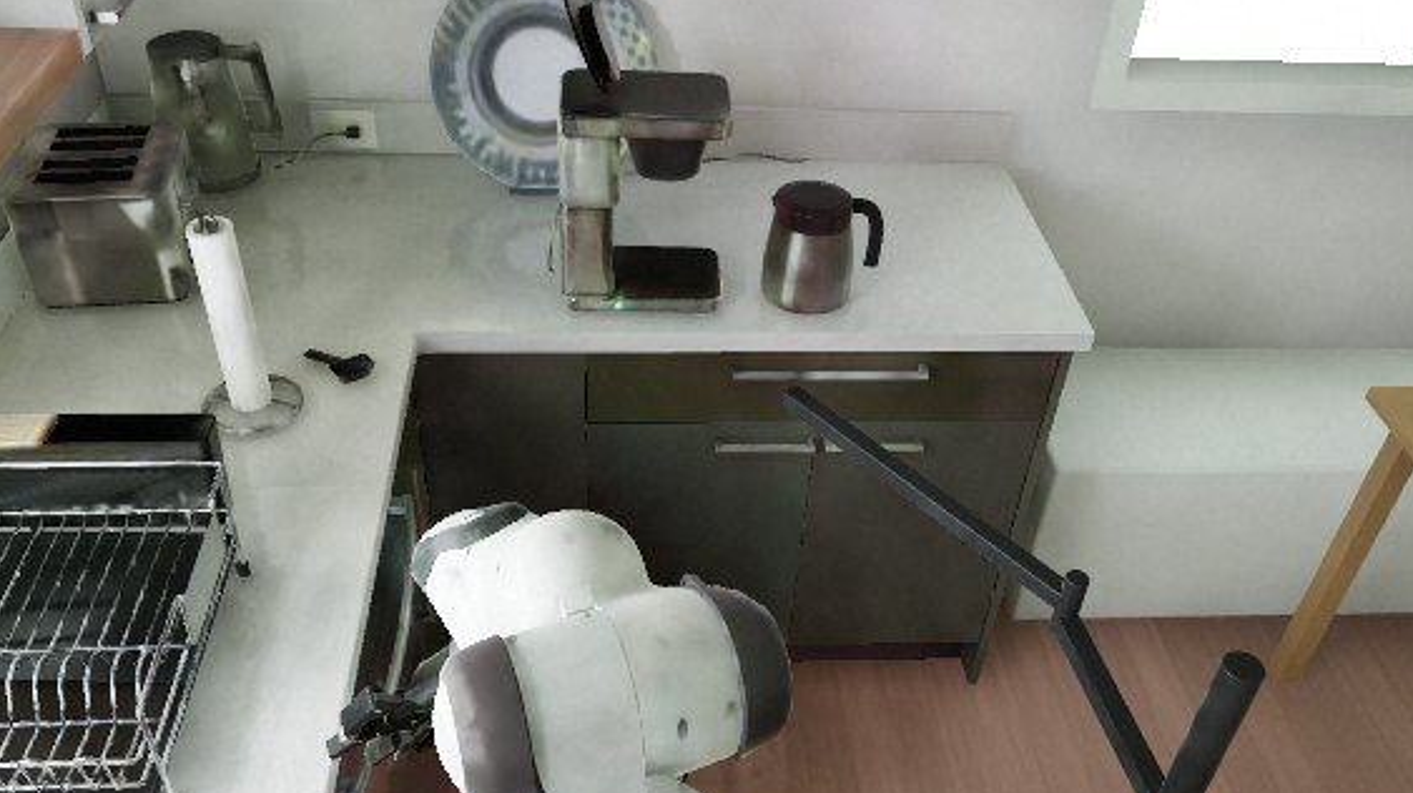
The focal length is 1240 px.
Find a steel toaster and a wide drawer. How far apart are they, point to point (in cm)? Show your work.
Steel toaster: at (126, 247), depth ≈ 191.5 cm
Wide drawer: at (826, 377), depth ≈ 206.3 cm
Gap across the image ≈ 111.2 cm
Depth gap = 206.3 − 191.5 = 14.8 cm
Straight-line distance = √(gap across the image² + depth gap²) = √(111.2² + 14.8²) = 112.2 cm
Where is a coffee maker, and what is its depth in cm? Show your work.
Location: (606, 94)
Edges: (557, 147), (704, 150)
Apparent size = √((704 − 557)² + (150 − 147)²) = 147 px
Physical size ≈ 22.7 cm
Depth = focal length × physical size / apparent size = 1240 × 22.7 / 147 = 191.5 cm
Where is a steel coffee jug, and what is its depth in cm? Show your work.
Location: (804, 284)
Edges: (813, 315), (831, 183)
Apparent size = √((831 − 813)² + (315 − 183)²) = 133 px
Physical size ≈ 21.7 cm
Depth = focal length × physical size / apparent size = 1240 × 21.7 / 133 = 202.3 cm
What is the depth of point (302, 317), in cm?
198.4
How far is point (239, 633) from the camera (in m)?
1.474
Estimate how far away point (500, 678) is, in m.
0.696
